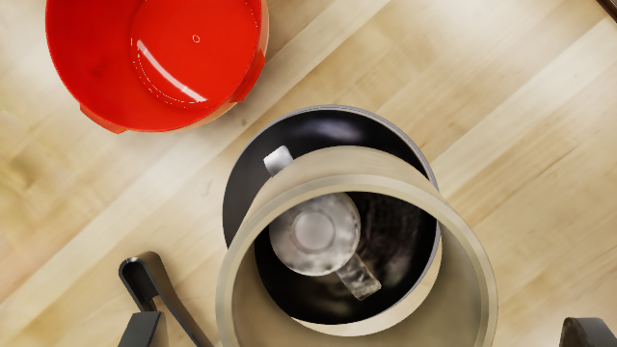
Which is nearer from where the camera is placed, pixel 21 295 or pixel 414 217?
pixel 414 217

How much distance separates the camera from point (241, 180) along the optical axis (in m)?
0.182

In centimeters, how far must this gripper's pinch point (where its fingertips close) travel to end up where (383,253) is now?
3.3

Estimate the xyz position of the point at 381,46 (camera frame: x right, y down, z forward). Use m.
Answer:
(0.051, -0.089, 0.410)

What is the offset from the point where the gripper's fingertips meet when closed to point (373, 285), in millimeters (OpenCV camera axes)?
(7, -3, 27)

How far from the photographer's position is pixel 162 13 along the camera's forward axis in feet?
1.398

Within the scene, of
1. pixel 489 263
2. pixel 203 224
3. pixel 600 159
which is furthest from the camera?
pixel 203 224

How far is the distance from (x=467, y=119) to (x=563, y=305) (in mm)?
142

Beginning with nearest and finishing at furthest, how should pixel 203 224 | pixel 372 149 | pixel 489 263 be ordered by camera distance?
pixel 489 263 → pixel 372 149 → pixel 203 224

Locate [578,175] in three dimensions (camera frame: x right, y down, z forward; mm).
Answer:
(182, 2, 395)

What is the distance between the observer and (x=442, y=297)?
0.548 feet

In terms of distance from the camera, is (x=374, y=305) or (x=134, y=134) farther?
(x=134, y=134)

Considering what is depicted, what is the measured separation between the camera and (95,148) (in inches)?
17.46

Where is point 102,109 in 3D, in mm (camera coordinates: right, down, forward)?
(-130, -41, 372)

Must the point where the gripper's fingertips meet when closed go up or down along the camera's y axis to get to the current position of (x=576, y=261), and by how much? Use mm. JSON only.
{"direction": "down", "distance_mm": 25}

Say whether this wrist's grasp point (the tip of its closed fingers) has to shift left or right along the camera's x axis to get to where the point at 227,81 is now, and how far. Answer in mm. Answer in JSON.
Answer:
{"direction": "left", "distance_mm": 70}

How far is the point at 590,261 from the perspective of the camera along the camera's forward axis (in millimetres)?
396

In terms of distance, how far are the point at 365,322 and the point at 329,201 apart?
288 mm

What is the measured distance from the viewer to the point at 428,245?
0.178 m

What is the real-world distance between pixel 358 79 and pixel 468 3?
9.0cm

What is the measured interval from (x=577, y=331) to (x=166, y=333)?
0.085 meters

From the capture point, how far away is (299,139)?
17.7 centimetres

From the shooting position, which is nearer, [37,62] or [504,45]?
[504,45]

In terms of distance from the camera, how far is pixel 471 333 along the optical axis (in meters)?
0.137

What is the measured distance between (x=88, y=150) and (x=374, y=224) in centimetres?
33.5

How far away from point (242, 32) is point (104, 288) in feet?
0.719

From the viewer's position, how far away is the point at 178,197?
0.435 metres
